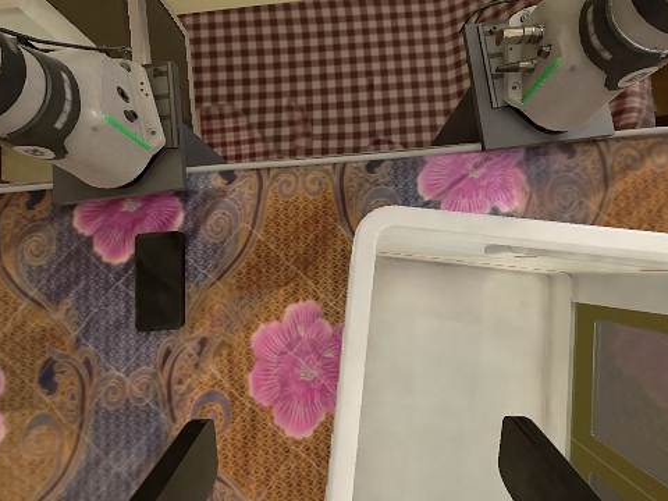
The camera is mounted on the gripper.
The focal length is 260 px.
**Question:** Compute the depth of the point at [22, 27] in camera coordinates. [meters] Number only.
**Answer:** 0.540

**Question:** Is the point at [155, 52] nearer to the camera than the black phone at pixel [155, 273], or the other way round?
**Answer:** black phone at pixel [155, 273]

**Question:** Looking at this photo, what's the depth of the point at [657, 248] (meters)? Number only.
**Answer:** 0.151

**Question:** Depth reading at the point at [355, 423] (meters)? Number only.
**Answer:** 0.156

